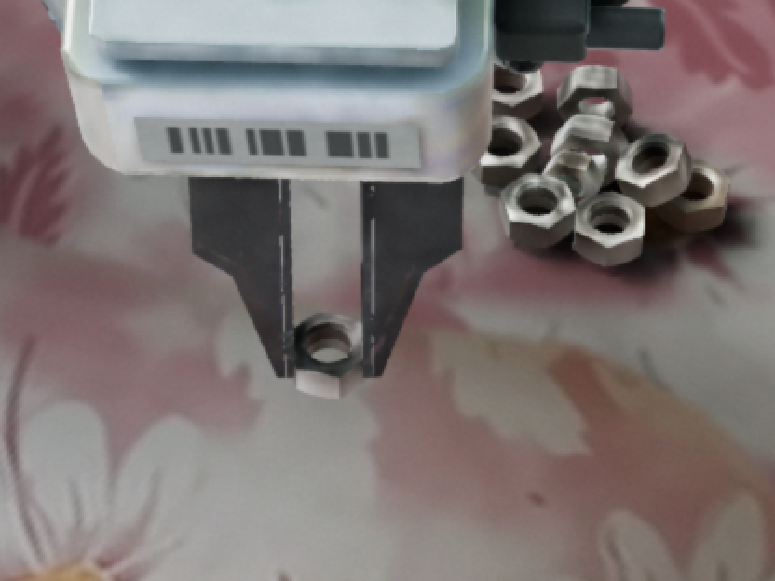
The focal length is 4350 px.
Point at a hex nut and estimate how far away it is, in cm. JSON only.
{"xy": [313, 377], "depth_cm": 57.1}
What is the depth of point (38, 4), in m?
0.686
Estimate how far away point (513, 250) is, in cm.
65.5
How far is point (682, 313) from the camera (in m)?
0.648
